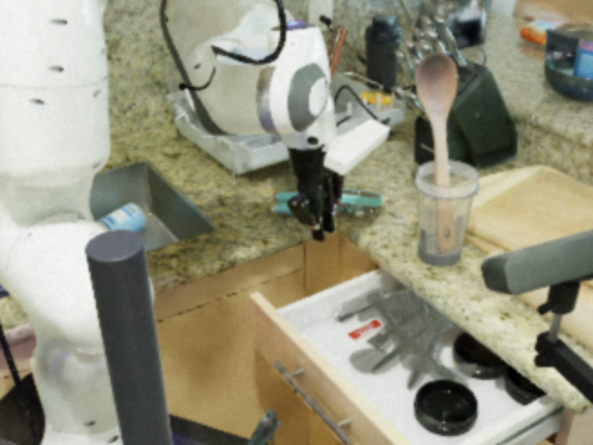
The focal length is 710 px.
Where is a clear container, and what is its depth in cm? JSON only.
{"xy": [445, 214], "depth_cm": 113.8}
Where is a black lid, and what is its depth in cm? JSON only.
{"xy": [443, 400], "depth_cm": 111.2}
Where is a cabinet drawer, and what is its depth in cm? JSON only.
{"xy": [313, 364], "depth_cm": 108.5}
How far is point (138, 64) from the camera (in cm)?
165.3
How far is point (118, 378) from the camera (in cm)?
37.2
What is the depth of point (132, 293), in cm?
34.4
